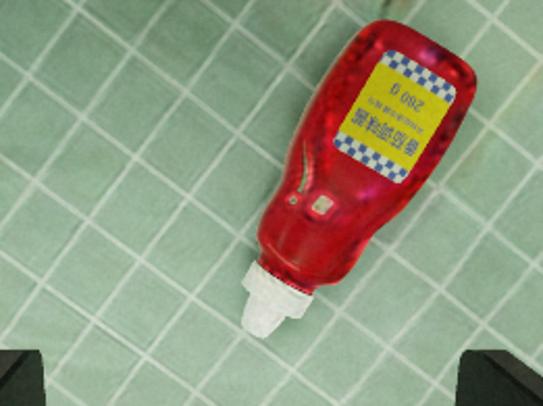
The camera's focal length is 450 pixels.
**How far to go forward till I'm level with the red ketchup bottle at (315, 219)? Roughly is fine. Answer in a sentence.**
The red ketchup bottle at (315, 219) lies ahead of the gripper tips, along the gripper axis, by 13 centimetres.

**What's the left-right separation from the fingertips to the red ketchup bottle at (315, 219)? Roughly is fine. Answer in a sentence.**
The lateral shift required before the jaws line up with the red ketchup bottle at (315, 219) is 4 centimetres right.

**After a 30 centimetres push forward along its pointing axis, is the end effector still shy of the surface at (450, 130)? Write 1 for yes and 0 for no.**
0

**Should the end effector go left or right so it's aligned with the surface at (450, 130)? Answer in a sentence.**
Relative to the end effector, the surface at (450, 130) falls on the right.

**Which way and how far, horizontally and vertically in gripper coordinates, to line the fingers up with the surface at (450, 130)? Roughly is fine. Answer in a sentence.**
The in-plane displacement from the gripper axis to the surface at (450, 130) amounts to 11 centimetres right and 5 centimetres up.

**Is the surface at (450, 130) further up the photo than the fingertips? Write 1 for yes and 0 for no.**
1.

